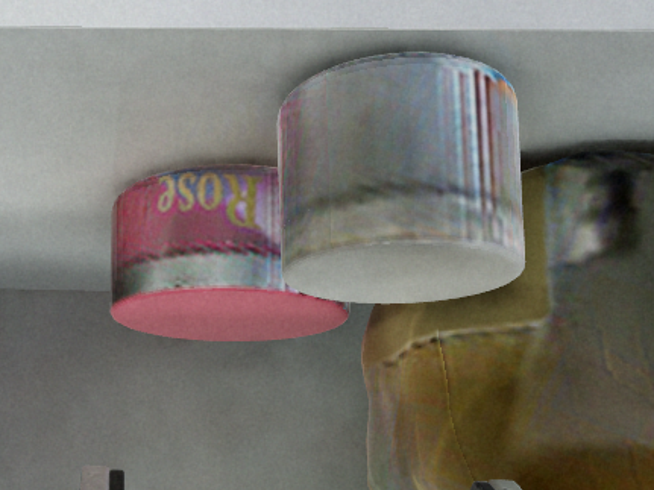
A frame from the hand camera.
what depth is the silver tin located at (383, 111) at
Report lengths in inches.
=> approximately 7.1 in
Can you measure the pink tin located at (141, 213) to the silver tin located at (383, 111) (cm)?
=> approximately 8.1 cm
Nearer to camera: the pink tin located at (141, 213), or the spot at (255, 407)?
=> the pink tin located at (141, 213)
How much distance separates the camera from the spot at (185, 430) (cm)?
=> approximately 34.7 cm
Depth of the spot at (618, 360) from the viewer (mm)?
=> approximately 212 mm
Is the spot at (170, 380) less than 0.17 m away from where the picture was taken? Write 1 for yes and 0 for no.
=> 0
